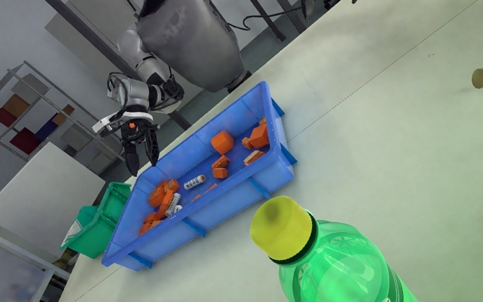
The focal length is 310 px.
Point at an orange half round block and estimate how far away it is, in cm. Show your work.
Position in the image: (225, 139)
Endpoints: (214, 148), (231, 136)
Apparent size = √((231 - 214)² + (148 - 136)²) = 21 px
Physical size ≈ 4.3 cm
Distance from the camera = focal length · physical size / apparent size = 310 · 4.3 / 21 = 63.5 cm
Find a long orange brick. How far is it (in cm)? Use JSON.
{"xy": [160, 212], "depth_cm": 60.9}
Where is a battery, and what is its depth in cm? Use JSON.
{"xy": [188, 186], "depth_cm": 62.3}
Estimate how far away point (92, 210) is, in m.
0.822
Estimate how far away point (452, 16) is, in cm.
44.6
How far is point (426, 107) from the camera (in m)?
0.366
